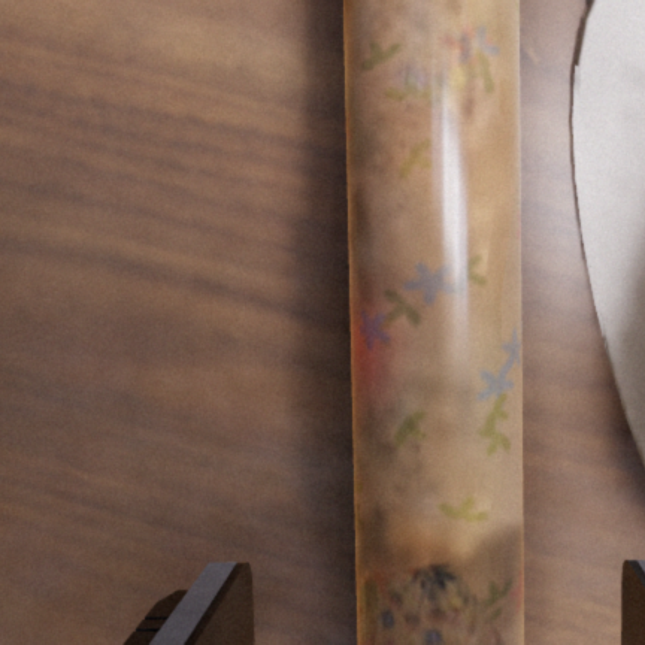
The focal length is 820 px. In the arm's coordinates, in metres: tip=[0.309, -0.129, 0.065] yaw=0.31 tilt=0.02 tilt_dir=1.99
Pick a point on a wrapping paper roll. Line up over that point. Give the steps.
Wrapping paper roll: pixel (454, 366)
Spot straight below the gripper: (436, 573)
Gap right in the image ≈ 0.004 m
Gap up in the image ≈ 0.043 m
Image right, in the arm's axes = (cos(yaw), sin(yaw)) = (cos(0.31), sin(0.31)) = (0.952, 0.305)
Image up, in the arm's axes = (-sin(yaw), cos(yaw)) = (-0.305, 0.952)
Move = gap right · image right + gap up · image up = 0.004 · (0.952, 0.305) + 0.043 · (-0.305, 0.952) = (-0.009, 0.042) m
Target = tip + move = (0.309, -0.129) + (-0.009, 0.042) = (0.300, -0.087) m
Length of the move = √((-0.009)² + 0.042²) = 0.043 m
Lined up to begin with (within 0.02 m)? 0.043 ≥ 0.02, so no
